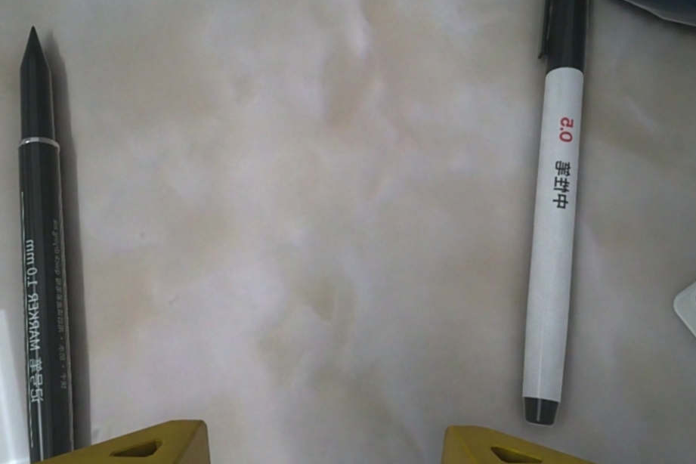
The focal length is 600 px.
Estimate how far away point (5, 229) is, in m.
0.169
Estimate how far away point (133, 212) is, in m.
0.170
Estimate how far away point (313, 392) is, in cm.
15.5
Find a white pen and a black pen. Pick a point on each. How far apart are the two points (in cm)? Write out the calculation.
White pen: pixel (548, 288), depth ≈ 15.2 cm
Black pen: pixel (41, 236), depth ≈ 15.7 cm
Difference across the image ≈ 13.1 cm
Depth difference = 15.7 - 15.2 = 0.5 cm
Distance = √(difference across the image² + depth difference²) = √(13.1² + 0.5²) = 13.1 cm
